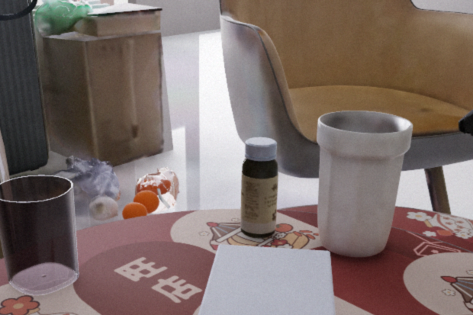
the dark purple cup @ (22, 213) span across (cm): 6.5
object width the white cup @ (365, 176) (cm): 7.7
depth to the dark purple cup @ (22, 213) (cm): 50.0
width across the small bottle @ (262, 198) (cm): 3.9
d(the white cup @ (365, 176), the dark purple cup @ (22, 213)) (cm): 31.0
